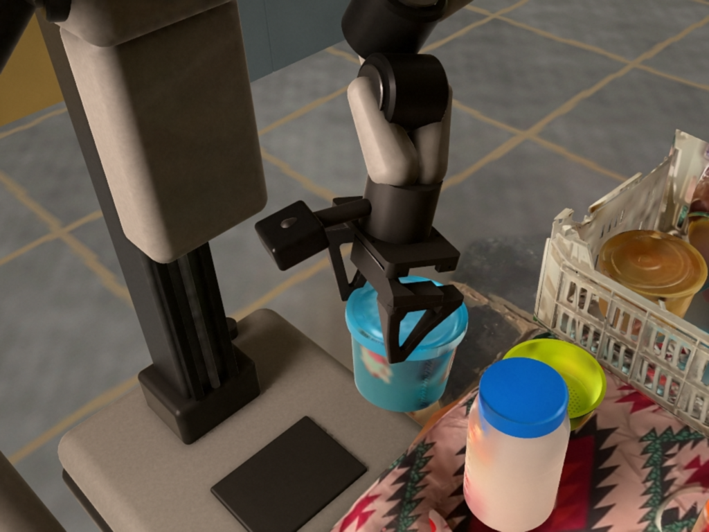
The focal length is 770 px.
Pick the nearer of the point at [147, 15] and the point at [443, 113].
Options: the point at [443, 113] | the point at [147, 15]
the point at [443, 113]
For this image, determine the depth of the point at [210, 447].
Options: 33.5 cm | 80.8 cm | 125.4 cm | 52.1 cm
125.4 cm
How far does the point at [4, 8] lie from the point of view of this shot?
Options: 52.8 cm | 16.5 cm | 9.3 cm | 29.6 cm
52.8 cm
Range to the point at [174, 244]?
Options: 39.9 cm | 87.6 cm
87.6 cm
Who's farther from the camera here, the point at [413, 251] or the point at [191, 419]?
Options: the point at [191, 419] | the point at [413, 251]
the point at [191, 419]
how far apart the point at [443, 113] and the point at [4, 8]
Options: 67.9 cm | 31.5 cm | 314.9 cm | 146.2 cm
31.5 cm
